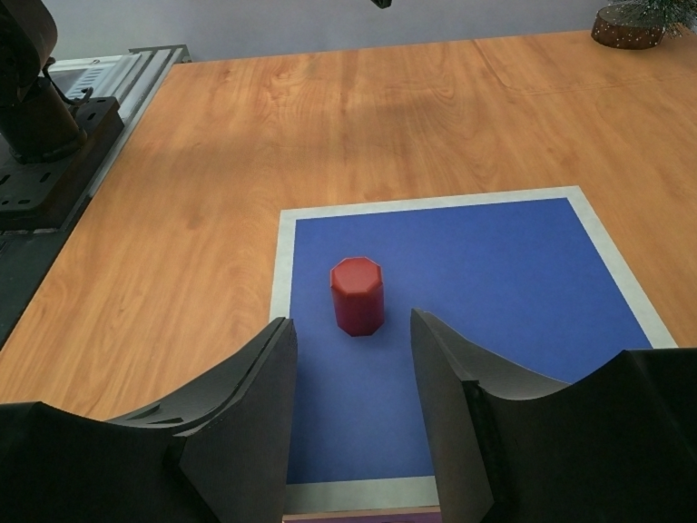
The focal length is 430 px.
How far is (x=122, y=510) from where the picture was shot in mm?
46

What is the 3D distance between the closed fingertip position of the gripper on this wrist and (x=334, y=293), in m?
0.01

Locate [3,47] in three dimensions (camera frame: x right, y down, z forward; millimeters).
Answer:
(-273, -169, 342)

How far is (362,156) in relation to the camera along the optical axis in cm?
43.8

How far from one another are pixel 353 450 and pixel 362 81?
1.644 feet

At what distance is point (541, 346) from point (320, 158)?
333 millimetres

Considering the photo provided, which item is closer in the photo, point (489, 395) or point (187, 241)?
point (489, 395)

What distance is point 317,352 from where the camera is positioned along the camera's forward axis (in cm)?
15.9

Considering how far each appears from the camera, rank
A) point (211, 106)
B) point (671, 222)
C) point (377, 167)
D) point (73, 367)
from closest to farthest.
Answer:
1. point (73, 367)
2. point (671, 222)
3. point (377, 167)
4. point (211, 106)

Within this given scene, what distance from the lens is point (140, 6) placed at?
63.4 centimetres

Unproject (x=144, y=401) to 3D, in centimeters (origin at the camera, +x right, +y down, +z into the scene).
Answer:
(-13.1, 9.0, 27.8)

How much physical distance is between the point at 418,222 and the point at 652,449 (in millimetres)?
170

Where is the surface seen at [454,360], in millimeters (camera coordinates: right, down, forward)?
(23, 21, 93)

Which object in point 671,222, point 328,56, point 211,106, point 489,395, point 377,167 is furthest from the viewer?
point 328,56

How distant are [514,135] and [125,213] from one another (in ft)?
1.28

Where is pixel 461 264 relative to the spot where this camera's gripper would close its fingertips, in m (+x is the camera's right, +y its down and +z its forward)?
(0.047, -0.016, 0.038)

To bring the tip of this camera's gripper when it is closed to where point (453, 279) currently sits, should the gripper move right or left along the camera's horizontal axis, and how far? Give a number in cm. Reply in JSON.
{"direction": "right", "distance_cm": 4.3}

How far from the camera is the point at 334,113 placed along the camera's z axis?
0.50m

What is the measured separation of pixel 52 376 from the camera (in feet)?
0.97

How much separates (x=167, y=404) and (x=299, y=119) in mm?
460

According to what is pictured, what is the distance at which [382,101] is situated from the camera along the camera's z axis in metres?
0.51

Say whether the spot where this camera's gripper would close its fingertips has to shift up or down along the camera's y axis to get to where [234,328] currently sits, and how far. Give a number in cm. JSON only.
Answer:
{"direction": "down", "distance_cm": 3.0}

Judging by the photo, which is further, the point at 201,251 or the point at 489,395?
the point at 201,251

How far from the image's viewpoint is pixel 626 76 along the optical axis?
1.646 feet

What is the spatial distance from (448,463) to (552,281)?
10.0 cm

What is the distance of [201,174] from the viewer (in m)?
0.44
